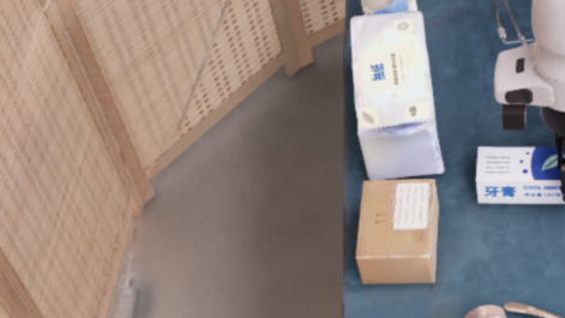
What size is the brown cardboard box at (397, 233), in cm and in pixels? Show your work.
Physical span ≈ 12.8 cm
Edges: (397, 180), (397, 282)
Span in pixels = 282 - 180 = 102 px
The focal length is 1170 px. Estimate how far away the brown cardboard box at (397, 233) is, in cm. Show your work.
Depth = focal length × physical span / span in pixels = 1170 × 12.8 / 102 = 146.8 cm
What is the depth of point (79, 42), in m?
2.167
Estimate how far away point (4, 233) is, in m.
1.915
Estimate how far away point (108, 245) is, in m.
2.366
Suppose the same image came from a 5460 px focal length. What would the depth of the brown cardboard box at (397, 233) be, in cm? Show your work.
Depth = focal length × physical span / span in pixels = 5460 × 12.8 / 102 = 685.2 cm
